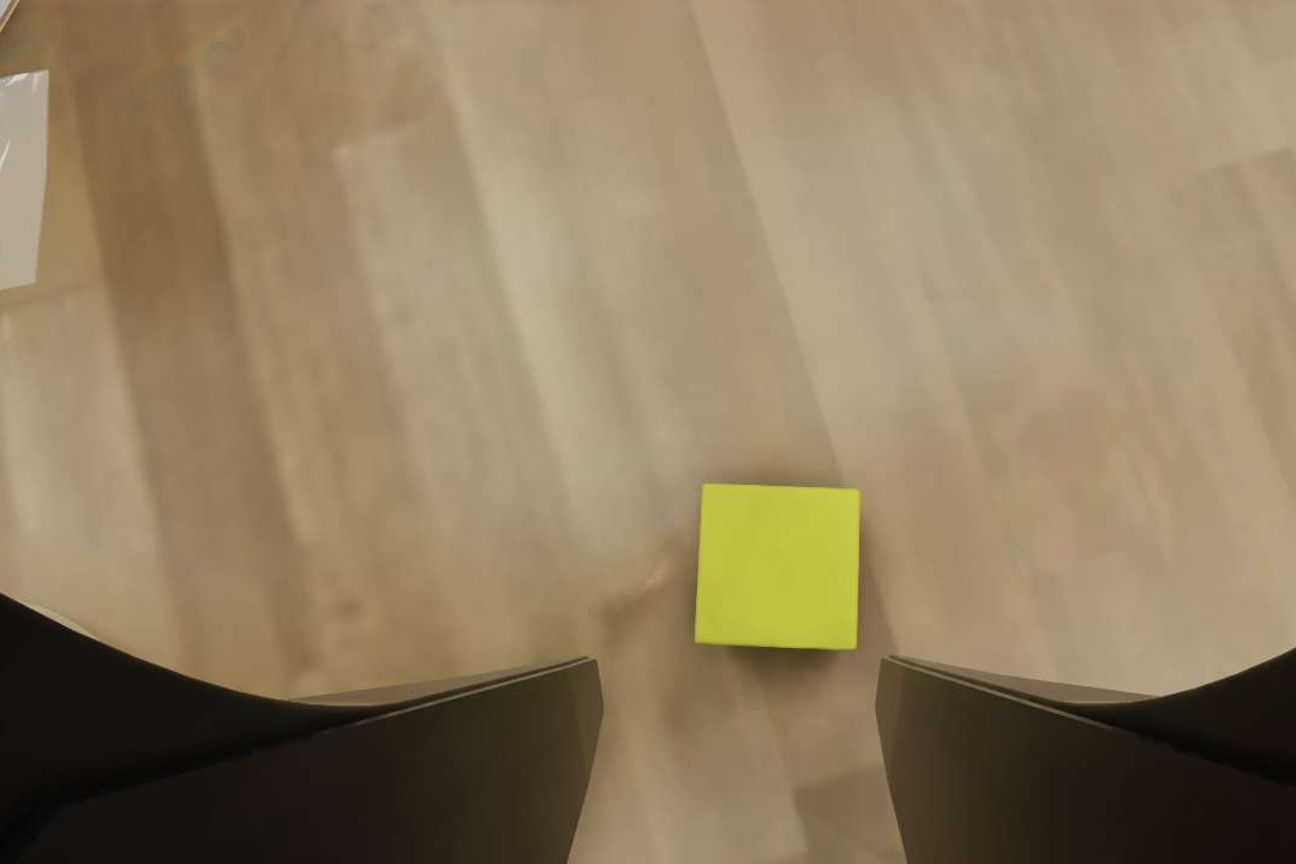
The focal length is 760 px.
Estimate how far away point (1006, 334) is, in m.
0.151
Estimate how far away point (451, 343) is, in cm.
15.4
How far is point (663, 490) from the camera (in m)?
0.149
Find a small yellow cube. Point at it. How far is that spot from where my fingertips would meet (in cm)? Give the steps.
Where the fingertips would meet: at (739, 680), depth: about 11.9 cm
Small yellow cube: at (765, 597), depth: about 12.0 cm
Ahead = object depth - fingertip depth = 12.0 - 11.9 = 0.1 cm
Right of the fingertips: about 0.4 cm
Down from the fingertips: about -1.3 cm
Total distance = sqrt(ahead^2 + right^2 + down^2) = sqrt(0.1^2 + 0.4^2 + (-1.3)^2) = 1.4 cm
